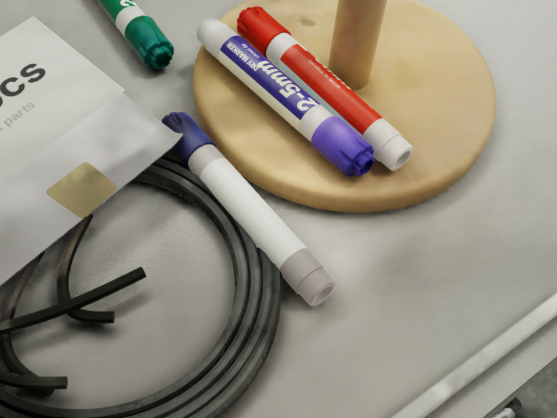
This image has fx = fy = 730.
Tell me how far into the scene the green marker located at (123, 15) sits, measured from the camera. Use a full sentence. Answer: From the viewpoint of this photo, the green marker located at (123, 15) is 41 cm away.
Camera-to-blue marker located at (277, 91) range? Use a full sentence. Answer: In this image, the depth of the blue marker located at (277, 91) is roughly 36 cm.
